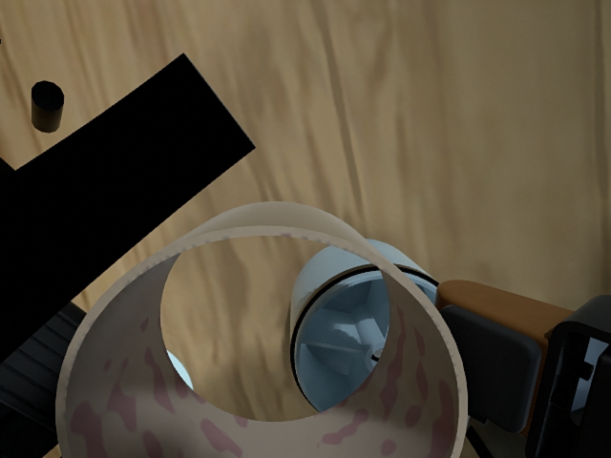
- How far back from the lens is pixel (x=43, y=428) in cm? Digits only.
= 7.3
- How far are the tape core near (x=96, y=410) and pixel (x=43, y=428) from each other in cm? Digits only.
= 1.1
- Would you say the tape core near (x=96, y=410) sits under 20 cm away from the camera?
= Yes.
- I'm trying to figure out if pixel (x=243, y=451) or pixel (x=317, y=387) is closer to the camera. Which?
= pixel (x=243, y=451)
- For this photo, is pixel (x=589, y=430) or pixel (x=393, y=337) closer to the camera?
= pixel (x=589, y=430)
- Please report the distance between the lens and pixel (x=351, y=364). Measure in cm. Digits only.
= 17.4
- If you measured straight from pixel (x=589, y=430) to pixel (x=351, y=364) with a ruler, what would you get in cm? Digits only.
= 12.1
- Give me the direct distance from pixel (x=393, y=337) to pixel (x=317, y=387). Measure in cm. Digits only.
= 6.0
